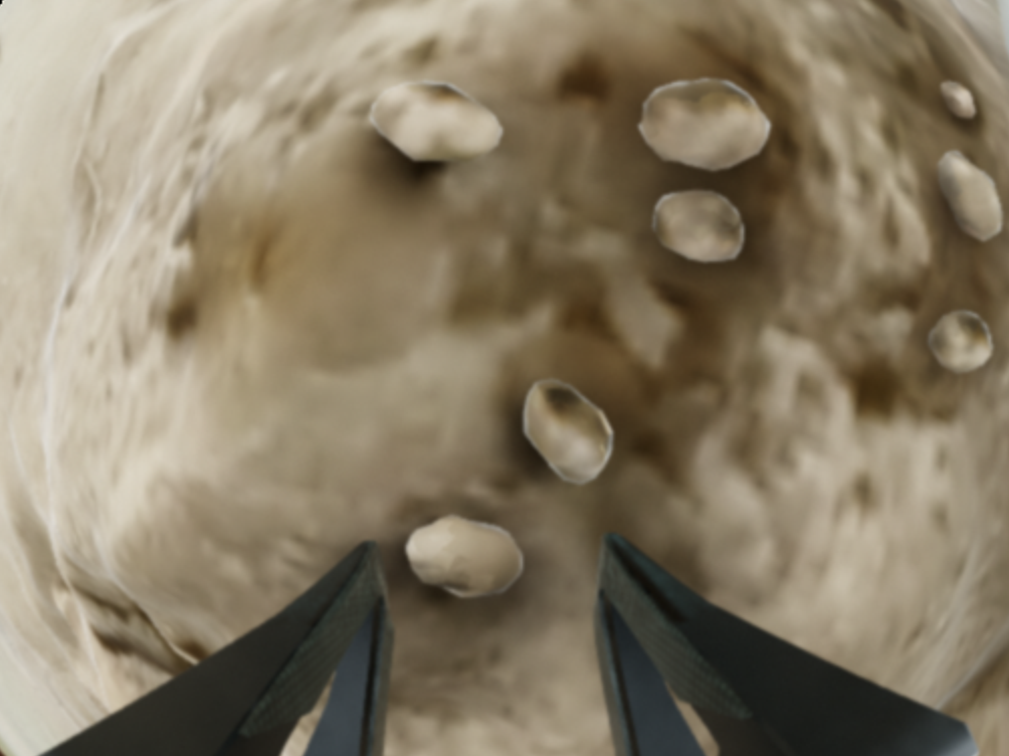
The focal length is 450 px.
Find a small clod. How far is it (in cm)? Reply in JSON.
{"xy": [457, 563], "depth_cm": 8.6}
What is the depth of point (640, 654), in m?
0.079
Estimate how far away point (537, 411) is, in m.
0.090
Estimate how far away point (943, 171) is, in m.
0.063
